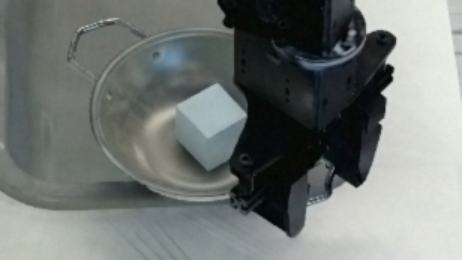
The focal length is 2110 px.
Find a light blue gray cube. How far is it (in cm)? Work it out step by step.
Location: (207, 140)
Endpoints: (186, 147), (235, 101)
Span in the image = √((235 − 186)² + (147 − 101)²) = 67 px
Real span ≈ 3.2 cm
Distance from the camera = focal length × real span / span in the image = 2110 × 3.2 / 67 = 100.8 cm
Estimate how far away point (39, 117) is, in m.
1.079
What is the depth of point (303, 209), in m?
0.903
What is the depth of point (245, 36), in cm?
85.9
